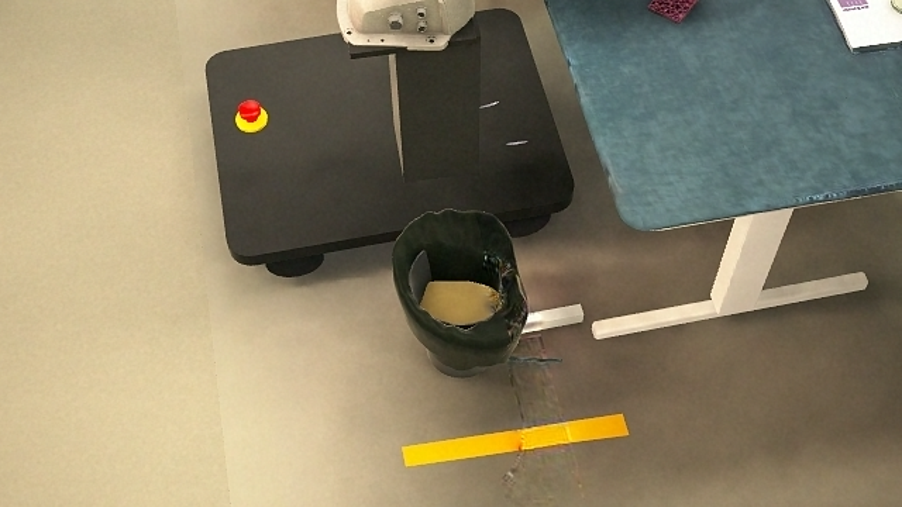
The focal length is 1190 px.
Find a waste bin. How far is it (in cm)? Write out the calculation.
Pixel: (484, 314)
Endpoints: (439, 212), (483, 371)
Apparent size = sqrt((483 - 439)**2 + (371 - 212)**2) = 165 px
True size ~ 30.8 cm
Distance = focal length * true size / apparent size = 1190 * 30.8 / 165 = 222.1 cm
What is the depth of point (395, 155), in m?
2.494
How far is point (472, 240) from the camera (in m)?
2.202
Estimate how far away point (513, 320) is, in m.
2.103
